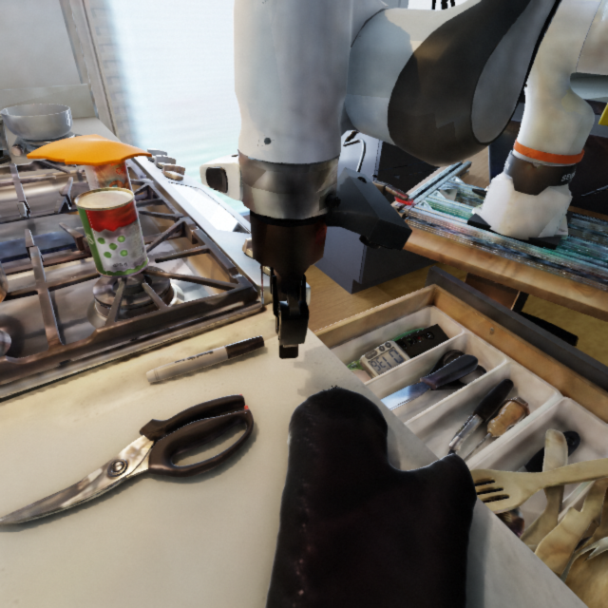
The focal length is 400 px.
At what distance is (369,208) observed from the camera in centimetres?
34.8

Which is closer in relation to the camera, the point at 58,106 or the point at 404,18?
the point at 404,18

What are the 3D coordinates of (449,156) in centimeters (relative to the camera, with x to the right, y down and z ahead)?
(10.8, -10.9, 29.3)

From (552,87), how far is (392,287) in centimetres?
166.4

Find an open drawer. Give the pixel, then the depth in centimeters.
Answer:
(559, 359), 64.0 centimeters

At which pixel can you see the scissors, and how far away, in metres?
[176, 441], 0.401 metres

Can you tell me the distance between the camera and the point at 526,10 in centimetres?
25.7

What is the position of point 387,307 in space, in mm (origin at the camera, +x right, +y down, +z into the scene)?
(155, 6, 741)

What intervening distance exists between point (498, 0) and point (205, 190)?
0.856 m

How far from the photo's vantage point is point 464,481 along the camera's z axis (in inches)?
13.95

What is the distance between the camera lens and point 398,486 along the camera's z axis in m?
0.344

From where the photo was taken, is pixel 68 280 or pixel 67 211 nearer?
pixel 68 280

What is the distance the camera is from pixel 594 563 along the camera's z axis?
0.441 metres

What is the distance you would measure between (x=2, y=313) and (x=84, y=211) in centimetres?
25.1

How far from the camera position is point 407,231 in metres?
0.340

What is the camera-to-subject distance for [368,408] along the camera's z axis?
1.358ft

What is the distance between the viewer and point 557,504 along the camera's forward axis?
483mm

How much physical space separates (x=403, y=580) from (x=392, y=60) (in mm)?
373

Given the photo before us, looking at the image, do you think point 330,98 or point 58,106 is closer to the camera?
point 330,98
